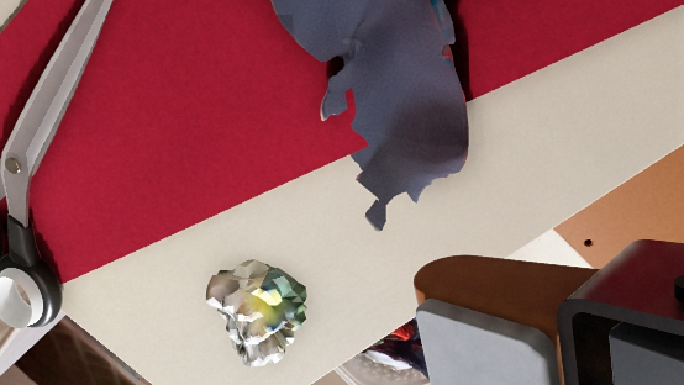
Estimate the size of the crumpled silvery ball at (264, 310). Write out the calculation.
True span ≈ 4.7 cm
Edge pixels: (238, 265), (286, 346)
Apparent span = sqrt((286 - 238)^2 + (346 - 265)^2) = 94 px
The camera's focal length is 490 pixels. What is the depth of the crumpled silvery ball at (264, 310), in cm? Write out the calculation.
Depth = focal length * true span / apparent span = 490 * 4.7 / 94 = 24.5 cm
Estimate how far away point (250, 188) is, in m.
0.23
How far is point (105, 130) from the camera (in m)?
0.24
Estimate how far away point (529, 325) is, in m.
0.07
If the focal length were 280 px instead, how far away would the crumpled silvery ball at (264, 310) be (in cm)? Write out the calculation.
Depth = focal length * true span / apparent span = 280 * 4.7 / 94 = 14.0 cm
